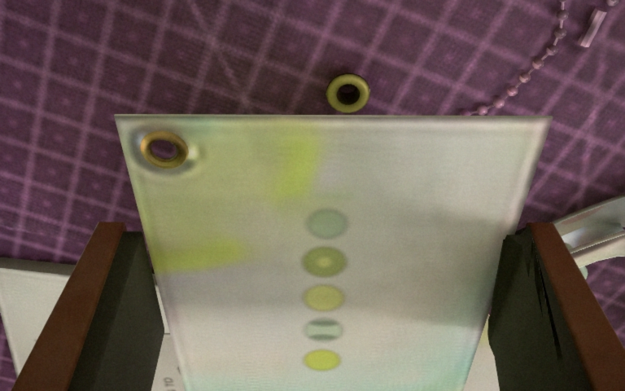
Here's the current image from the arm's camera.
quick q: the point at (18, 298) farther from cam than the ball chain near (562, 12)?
Yes
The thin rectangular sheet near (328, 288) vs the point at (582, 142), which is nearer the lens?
The thin rectangular sheet near (328, 288)
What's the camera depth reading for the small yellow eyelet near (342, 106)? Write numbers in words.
Thirteen centimetres
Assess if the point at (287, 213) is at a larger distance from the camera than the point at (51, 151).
No
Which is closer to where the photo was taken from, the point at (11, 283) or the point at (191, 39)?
The point at (191, 39)
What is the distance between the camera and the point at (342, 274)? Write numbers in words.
Eleven centimetres
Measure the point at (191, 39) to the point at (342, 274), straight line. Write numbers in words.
Six centimetres
